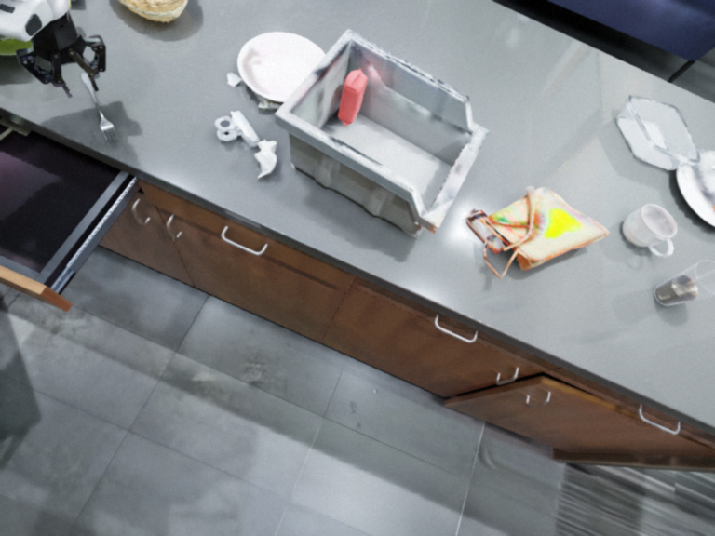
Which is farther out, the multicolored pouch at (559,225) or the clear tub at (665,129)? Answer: the clear tub
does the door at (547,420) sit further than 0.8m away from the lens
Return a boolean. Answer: true
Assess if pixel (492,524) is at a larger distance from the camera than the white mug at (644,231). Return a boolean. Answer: true
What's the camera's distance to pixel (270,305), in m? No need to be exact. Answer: 1.4m
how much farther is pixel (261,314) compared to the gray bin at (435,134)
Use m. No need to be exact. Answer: 0.6m
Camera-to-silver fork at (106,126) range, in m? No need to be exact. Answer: 0.9m
